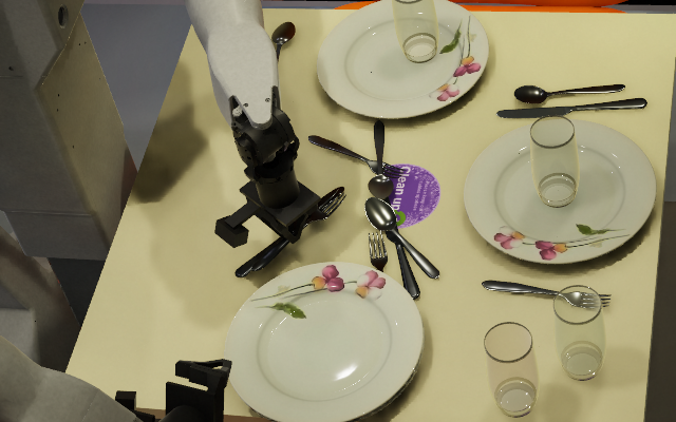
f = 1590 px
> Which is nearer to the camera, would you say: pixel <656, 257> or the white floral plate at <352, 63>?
Pixel <656, 257>
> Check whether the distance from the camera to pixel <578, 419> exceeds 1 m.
Yes
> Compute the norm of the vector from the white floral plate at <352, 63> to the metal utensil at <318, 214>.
Approximately 0.32 m
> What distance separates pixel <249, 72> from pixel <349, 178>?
Approximately 0.31 m
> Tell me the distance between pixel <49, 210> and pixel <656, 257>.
Approximately 0.89 m
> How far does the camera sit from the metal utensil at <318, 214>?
Approximately 2.32 m
